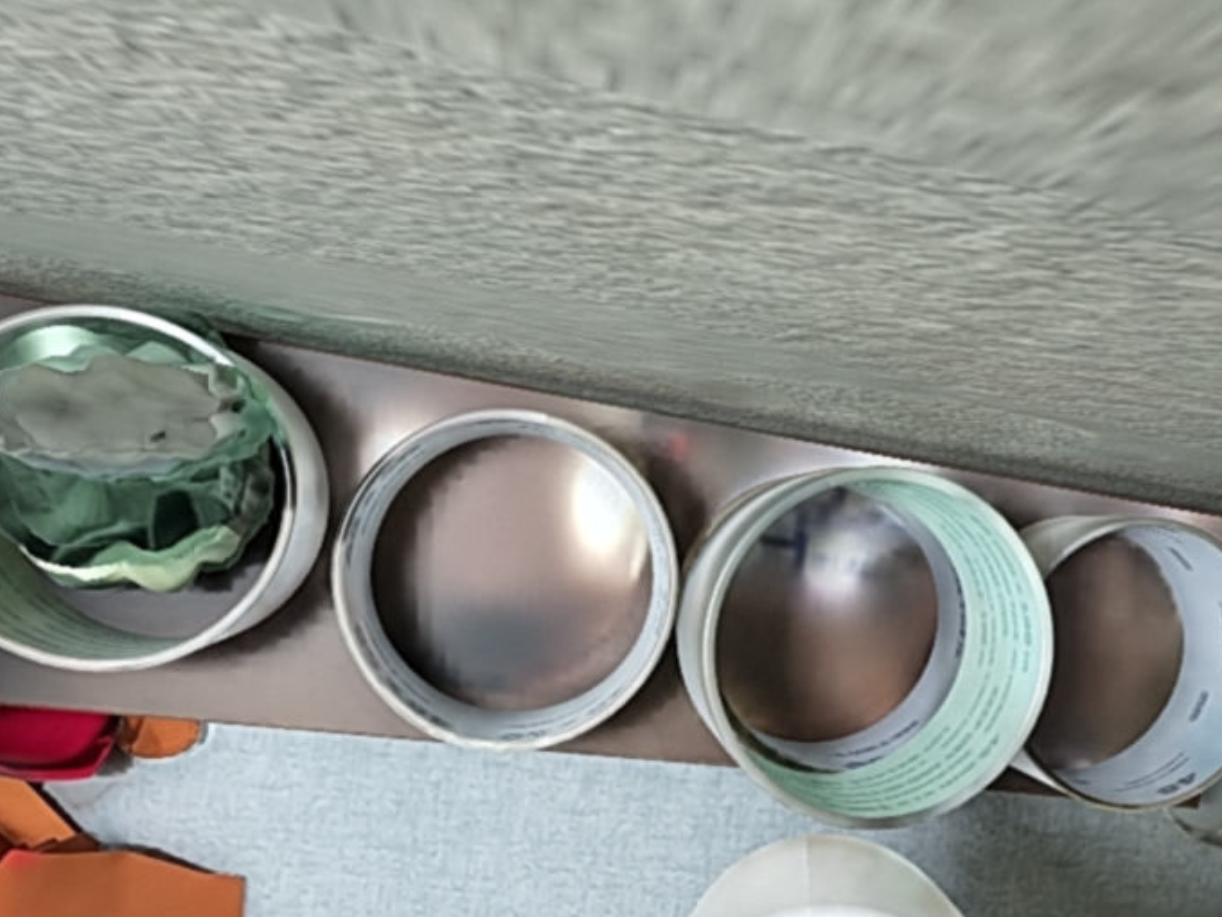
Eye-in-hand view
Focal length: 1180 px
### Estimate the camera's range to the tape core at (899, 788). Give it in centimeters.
Looks like 28.4cm.

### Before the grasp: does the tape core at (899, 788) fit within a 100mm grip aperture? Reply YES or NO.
YES

